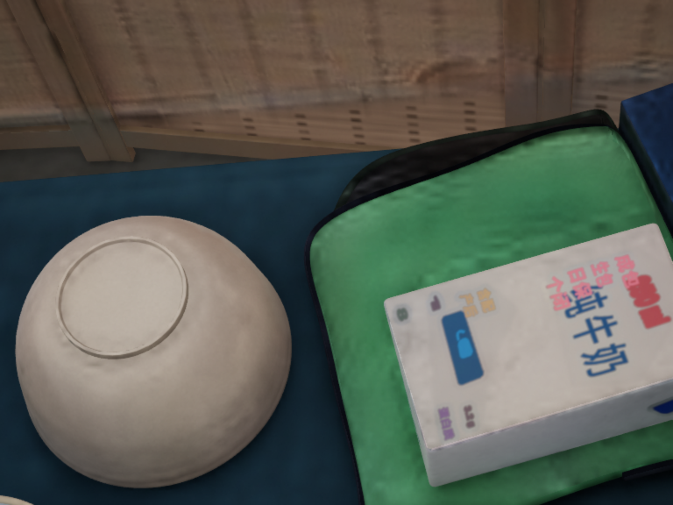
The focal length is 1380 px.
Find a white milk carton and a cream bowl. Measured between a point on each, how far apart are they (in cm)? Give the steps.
White milk carton: pixel (513, 365), depth ≈ 50.8 cm
Cream bowl: pixel (133, 383), depth ≈ 52.5 cm
Difference across the image ≈ 14.3 cm
Depth difference = 52.5 - 50.8 = 1.7 cm
Straight-line distance = √(difference across the image² + depth difference²) = √(14.3² + 1.7²) = 14.4 cm
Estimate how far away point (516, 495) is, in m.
0.525
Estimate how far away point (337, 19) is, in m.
1.322
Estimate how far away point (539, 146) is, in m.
0.600
